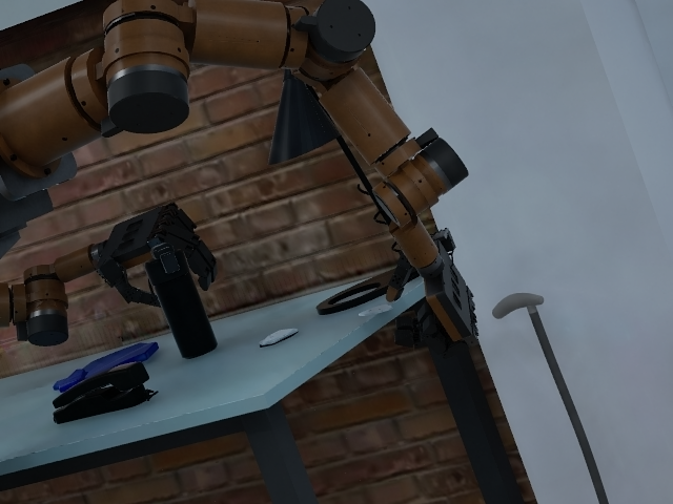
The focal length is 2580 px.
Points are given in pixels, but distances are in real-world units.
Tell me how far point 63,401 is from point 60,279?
0.540m

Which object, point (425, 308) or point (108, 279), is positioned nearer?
point (425, 308)

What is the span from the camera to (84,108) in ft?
12.911

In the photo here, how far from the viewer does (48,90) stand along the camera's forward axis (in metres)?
3.956

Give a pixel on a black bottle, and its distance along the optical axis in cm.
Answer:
(194,321), 459.8 cm

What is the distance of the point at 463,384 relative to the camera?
469.8cm

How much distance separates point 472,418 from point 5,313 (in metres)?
0.904

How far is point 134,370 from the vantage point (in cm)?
432.5

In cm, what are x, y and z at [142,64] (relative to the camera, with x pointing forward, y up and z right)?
(386.8, 28.1, -29.0)

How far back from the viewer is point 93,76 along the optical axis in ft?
12.899

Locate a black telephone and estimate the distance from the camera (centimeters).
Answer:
[135, 373], 432.5 centimeters

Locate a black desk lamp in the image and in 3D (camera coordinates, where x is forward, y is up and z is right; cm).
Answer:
(298,123), at (452.7, 22.6, -6.7)

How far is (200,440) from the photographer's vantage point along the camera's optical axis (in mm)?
4203

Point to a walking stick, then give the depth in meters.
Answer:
(524,298), 4.385 meters

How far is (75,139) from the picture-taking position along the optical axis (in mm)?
3979

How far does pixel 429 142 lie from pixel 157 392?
2.081ft

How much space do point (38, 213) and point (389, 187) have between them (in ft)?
1.890

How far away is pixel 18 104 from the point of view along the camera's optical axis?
3.989m

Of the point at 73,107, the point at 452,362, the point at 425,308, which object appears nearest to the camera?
the point at 73,107

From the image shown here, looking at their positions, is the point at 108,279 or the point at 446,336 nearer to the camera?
the point at 446,336

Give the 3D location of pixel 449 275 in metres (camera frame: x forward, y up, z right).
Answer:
(4.243, -0.039, 0.186)
